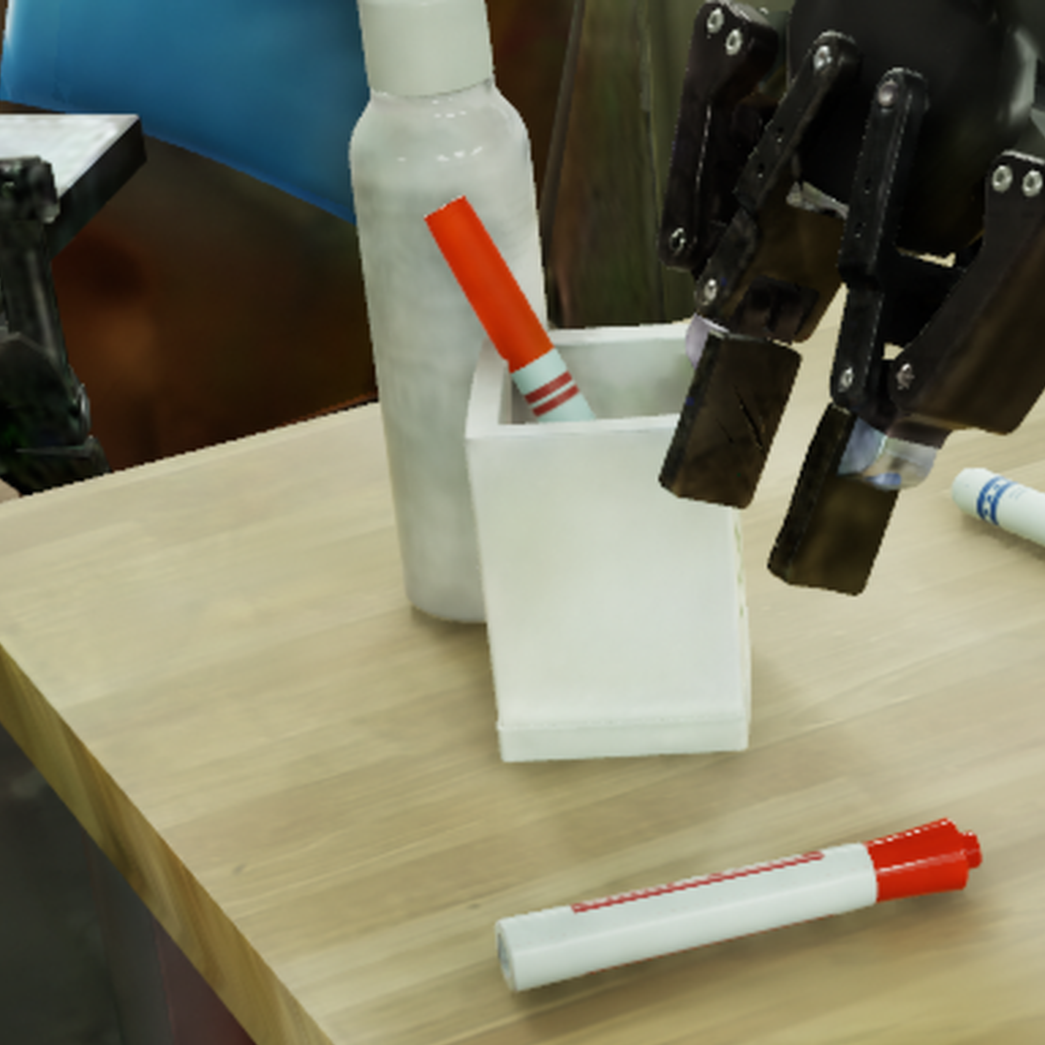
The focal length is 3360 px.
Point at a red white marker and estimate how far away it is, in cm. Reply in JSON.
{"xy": [804, 883], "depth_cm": 81.4}
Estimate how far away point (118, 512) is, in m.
1.062
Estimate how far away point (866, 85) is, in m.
0.695
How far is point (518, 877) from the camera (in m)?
0.854
